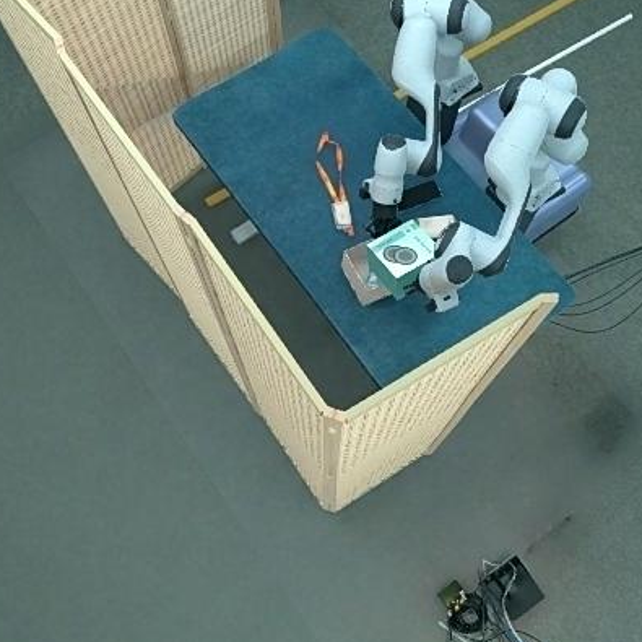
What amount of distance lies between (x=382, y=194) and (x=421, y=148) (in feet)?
0.55

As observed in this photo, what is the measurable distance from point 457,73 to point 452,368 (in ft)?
4.65

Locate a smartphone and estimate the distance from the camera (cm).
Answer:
[405,203], 231.3 cm

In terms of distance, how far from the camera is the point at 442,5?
72.12 inches

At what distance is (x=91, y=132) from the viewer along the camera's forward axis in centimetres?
191.6

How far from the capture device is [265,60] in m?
2.54

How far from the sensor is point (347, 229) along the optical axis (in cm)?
228.9

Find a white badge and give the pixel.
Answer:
(338, 215)

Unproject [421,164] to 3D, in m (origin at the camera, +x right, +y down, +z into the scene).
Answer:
(0.286, -0.442, 1.935)

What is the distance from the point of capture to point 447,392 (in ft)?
5.32

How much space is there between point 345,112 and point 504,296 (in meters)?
0.88

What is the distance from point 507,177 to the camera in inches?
64.78

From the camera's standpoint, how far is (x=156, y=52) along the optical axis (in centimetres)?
247.8

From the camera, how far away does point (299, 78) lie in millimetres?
2515

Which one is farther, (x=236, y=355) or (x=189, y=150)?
(x=189, y=150)

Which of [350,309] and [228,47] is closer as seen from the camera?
[350,309]

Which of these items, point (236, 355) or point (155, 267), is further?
point (155, 267)

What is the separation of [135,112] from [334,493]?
1.60m

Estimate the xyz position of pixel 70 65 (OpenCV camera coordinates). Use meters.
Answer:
(-0.533, -0.543, 1.449)
